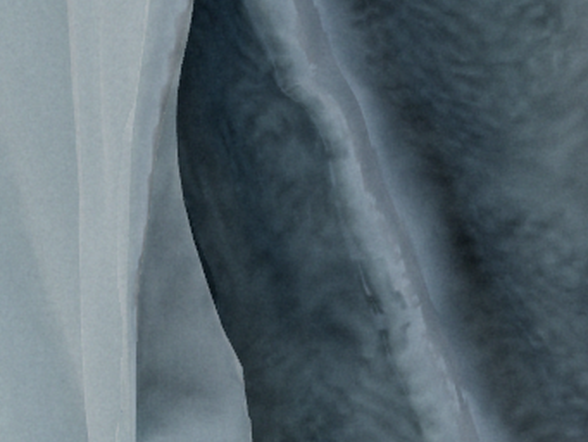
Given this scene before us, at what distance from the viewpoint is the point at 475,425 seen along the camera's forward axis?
0.336 ft

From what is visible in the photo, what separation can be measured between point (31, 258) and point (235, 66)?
0.06 meters

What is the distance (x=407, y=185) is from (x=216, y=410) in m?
0.03

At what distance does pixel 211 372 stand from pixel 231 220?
26 millimetres

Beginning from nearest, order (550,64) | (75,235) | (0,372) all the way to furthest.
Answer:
(550,64), (75,235), (0,372)

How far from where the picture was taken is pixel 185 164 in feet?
0.34

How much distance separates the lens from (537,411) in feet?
0.34

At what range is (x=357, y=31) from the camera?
0.10 metres

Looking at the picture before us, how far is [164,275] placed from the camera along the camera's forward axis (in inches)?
3.06

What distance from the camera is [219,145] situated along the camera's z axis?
0.330 ft

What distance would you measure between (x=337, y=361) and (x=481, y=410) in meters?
0.01

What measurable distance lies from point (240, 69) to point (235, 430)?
0.03 m

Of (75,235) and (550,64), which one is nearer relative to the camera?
(550,64)

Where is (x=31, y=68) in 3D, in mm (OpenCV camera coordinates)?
(-27, -16, 134)

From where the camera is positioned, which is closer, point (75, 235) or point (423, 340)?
point (423, 340)

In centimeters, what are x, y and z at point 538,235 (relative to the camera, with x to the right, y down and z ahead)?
(1.8, 0.1, 9.8)

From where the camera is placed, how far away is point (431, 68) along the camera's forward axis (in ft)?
0.33

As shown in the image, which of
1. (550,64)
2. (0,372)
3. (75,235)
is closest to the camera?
(550,64)

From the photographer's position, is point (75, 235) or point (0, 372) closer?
point (75, 235)

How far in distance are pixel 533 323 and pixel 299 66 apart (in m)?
0.03

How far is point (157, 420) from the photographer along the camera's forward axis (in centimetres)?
7.5

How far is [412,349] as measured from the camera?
96 mm

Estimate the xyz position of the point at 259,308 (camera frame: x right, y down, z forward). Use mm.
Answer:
(-3, 7, 102)
